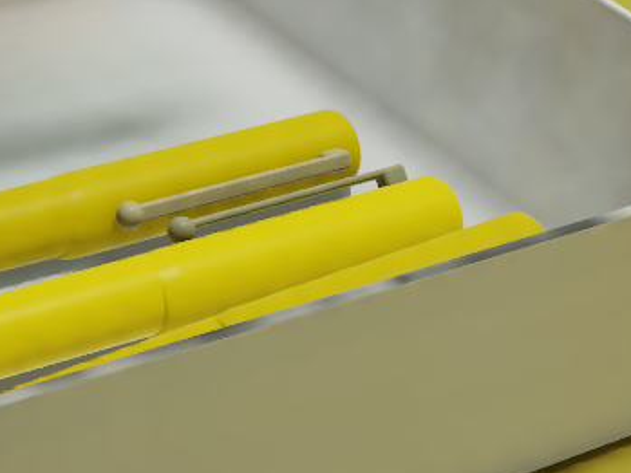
Q: depth from camera for the point at column 75, row 107
I need it in cm.
A: 47.8 centimetres
Q: What depth would a depth sensor at the camera report for the point at column 470, row 222, in cm?
A: 45.7 centimetres
Q: Using depth, how far is the point at column 75, row 107 from the point at column 235, row 342, in cm?
A: 15.6 centimetres
Q: What is the depth value of the point at column 503, row 376, in cm?
A: 37.3 centimetres
Q: camera to the point at column 235, row 342 distance pls
I need it in cm.
A: 33.1 centimetres
Q: What distance separates the point at column 630, row 306 from the camera, in cm?
A: 38.3 centimetres
